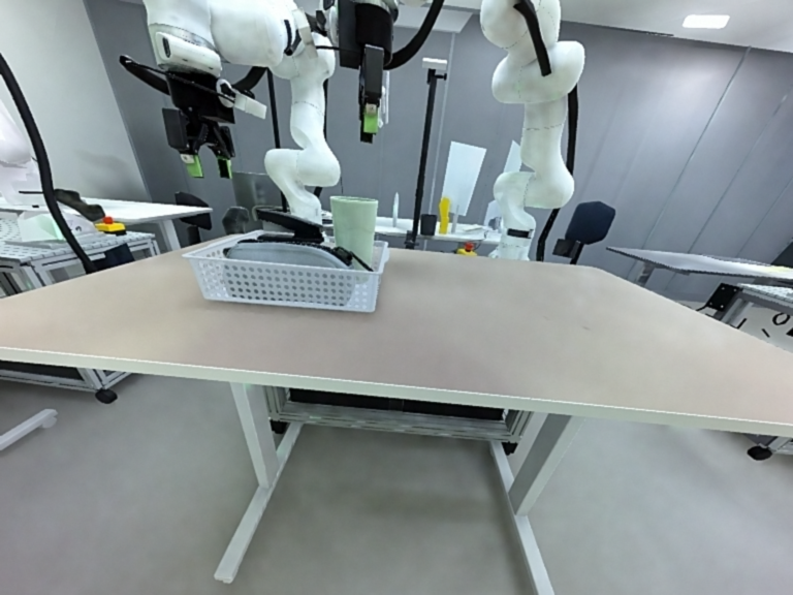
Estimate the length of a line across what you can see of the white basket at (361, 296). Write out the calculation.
Physical size ≈ 27.8 cm
Opposite edges: (190, 261), (380, 276)
Apparent size = √((380 - 190)² + (276 - 261)²) = 191 px
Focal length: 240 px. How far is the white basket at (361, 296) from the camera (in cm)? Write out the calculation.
Distance from the camera = focal length · physical size / apparent size = 240 · 27.8 / 191 = 34.9 cm
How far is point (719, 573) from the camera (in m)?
0.80
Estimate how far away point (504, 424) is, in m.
1.07
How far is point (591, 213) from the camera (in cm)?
143.9
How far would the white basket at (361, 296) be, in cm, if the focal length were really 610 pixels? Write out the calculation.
Distance from the camera = focal length · physical size / apparent size = 610 · 27.8 / 191 = 88.8 cm
